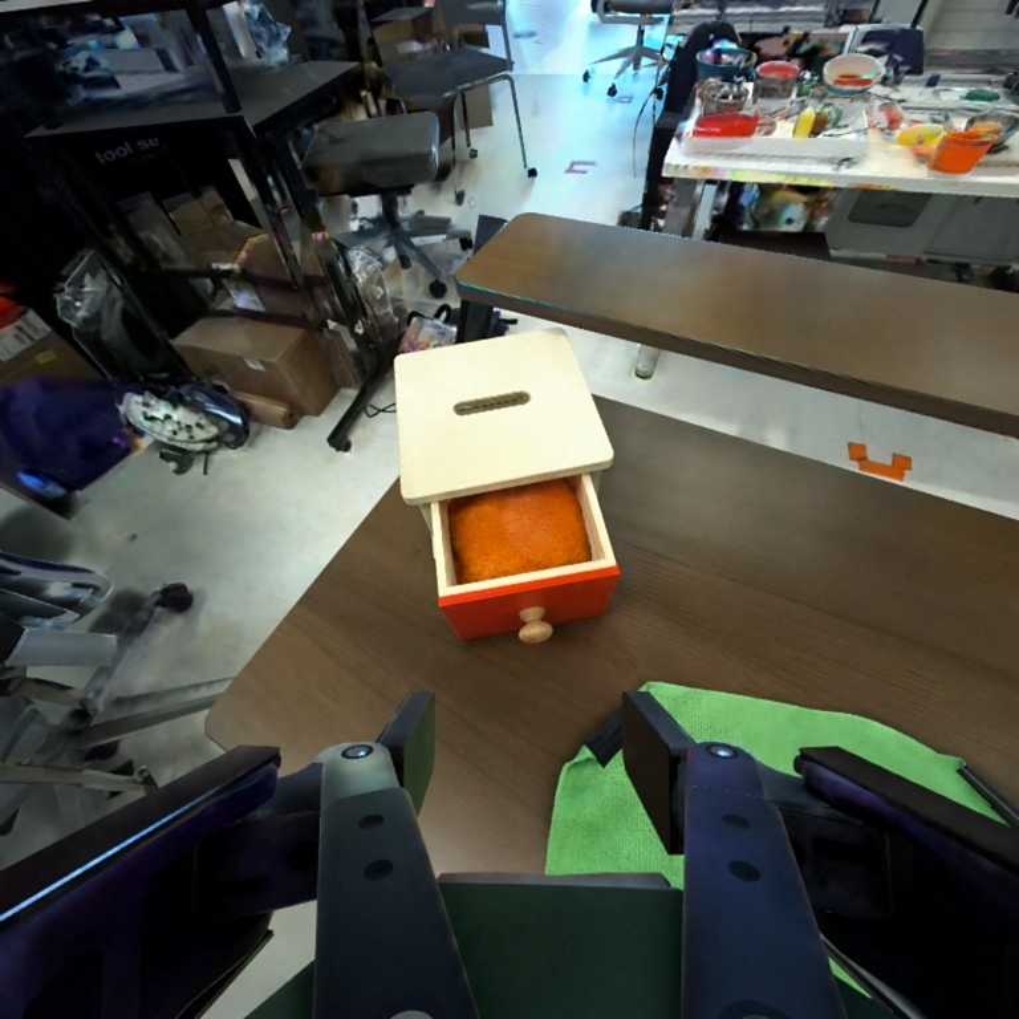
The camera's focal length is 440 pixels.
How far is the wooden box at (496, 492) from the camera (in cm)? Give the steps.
Physical size ~ 13.4 cm
Opposite edges: (419, 507), (600, 474)
Apparent size = sqrt((600 - 419)**2 + (507 - 474)**2) = 184 px
Distance = focal length * physical size / apparent size = 440 * 13.4 / 184 = 32.0 cm
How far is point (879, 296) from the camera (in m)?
0.346
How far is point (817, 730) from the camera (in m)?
0.298
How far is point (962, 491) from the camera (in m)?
1.185
